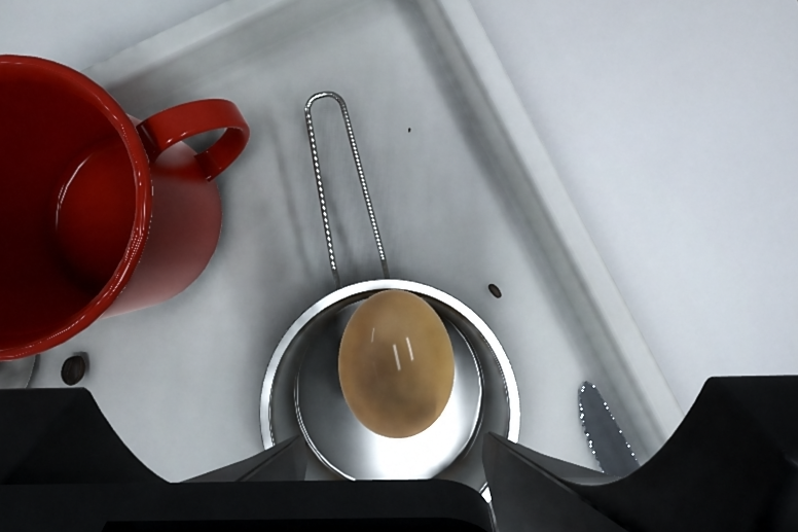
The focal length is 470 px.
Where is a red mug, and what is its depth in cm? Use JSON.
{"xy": [118, 216], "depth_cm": 21.8}
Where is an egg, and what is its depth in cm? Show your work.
Pixel: (416, 368)
Endpoints: (396, 289), (396, 439)
Apparent size = 439 − 289 = 150 px
Real size ≈ 5.5 cm
Depth = focal length × real size / apparent size = 470 × 5.5 / 150 = 17.2 cm
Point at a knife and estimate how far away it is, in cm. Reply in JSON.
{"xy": [602, 433], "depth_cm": 20.4}
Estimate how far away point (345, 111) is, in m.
0.185
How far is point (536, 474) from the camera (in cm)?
9.8
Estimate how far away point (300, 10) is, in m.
0.210
